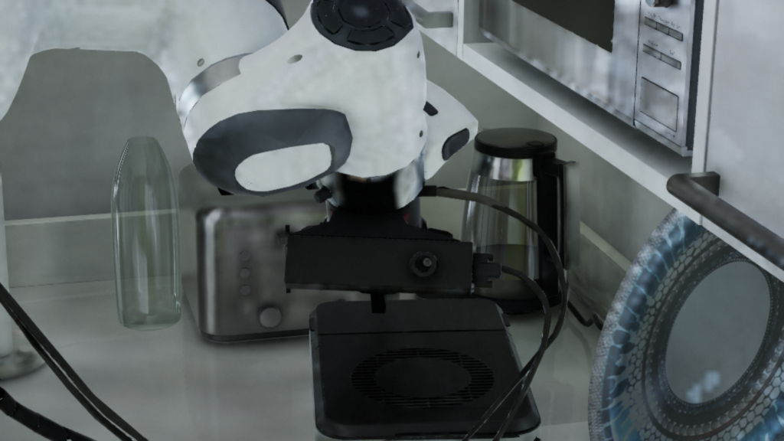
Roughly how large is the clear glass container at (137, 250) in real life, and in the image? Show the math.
True size ~ 27.6 cm
Edges: (141, 136), (149, 330)
Apparent size = sqrt((149 - 141)**2 + (330 - 136)**2) = 194 px
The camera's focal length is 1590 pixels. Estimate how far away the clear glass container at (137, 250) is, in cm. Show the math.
Distance from the camera = focal length * true size / apparent size = 1590 * 27.6 / 194 = 226.2 cm
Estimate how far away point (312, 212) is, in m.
2.19
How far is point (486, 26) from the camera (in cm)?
160.3
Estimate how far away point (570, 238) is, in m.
2.24
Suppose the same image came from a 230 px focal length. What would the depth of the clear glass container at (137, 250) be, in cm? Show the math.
Distance from the camera = focal length * true size / apparent size = 230 * 27.6 / 194 = 32.7 cm
